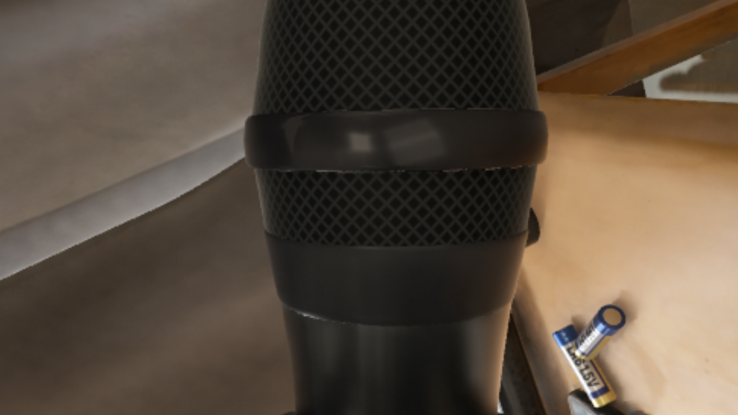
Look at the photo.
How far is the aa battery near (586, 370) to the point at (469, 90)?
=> 0.339 m
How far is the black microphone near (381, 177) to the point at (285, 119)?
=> 0.016 m
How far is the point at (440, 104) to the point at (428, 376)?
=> 0.041 m
